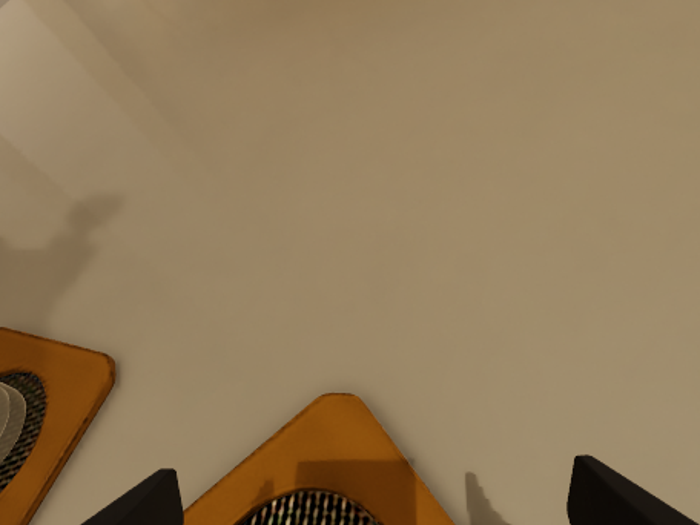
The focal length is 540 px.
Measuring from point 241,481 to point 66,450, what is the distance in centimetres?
12.3

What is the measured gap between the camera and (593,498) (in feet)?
0.30

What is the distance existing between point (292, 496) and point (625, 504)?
19.4 cm

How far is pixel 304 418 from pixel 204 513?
0.202 ft

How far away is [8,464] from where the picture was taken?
33.1 cm

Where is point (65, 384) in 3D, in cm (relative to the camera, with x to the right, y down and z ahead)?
(-17.5, 7.7, 34.7)

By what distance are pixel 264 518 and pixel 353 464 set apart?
0.05 metres

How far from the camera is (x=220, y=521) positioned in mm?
252

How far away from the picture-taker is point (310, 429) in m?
0.26

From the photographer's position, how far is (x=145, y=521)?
0.301ft

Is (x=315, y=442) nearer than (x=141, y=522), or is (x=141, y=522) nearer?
(x=141, y=522)

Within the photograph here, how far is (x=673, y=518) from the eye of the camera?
74 millimetres

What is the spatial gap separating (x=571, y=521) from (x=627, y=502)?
1.03 inches

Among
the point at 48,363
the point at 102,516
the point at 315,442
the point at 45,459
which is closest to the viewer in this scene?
the point at 102,516

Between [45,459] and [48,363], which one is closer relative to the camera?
[45,459]

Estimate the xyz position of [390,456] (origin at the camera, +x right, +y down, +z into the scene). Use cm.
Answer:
(1.8, 8.6, 23.7)

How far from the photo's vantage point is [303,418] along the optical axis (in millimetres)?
266

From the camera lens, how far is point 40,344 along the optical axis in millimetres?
380

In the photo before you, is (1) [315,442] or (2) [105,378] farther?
(2) [105,378]

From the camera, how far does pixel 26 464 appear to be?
0.32 m

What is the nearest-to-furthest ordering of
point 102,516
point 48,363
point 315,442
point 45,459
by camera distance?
point 102,516 < point 315,442 < point 45,459 < point 48,363

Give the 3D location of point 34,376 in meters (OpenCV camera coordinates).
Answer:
(-0.204, 0.076, 0.368)
